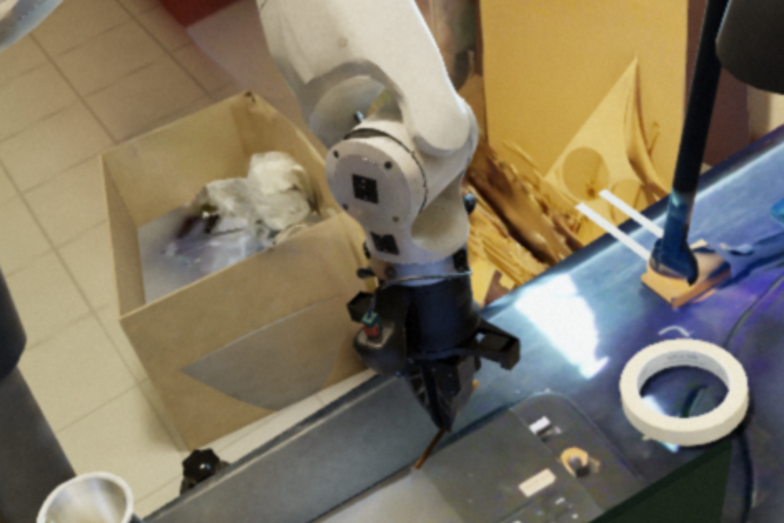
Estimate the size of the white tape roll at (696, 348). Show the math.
True span ≈ 10.2 cm
Edges: (620, 393), (746, 393)
Span in pixels = 746 - 620 = 126 px
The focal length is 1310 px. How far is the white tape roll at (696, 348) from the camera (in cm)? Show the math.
Distance = focal length * true span / span in pixels = 1310 * 10.2 / 126 = 106.0 cm
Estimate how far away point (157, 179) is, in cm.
242.8
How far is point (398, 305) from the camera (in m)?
0.96
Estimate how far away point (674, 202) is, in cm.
115.7
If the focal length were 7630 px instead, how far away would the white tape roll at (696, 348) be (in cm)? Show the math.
Distance = focal length * true span / span in pixels = 7630 * 10.2 / 126 = 617.7 cm
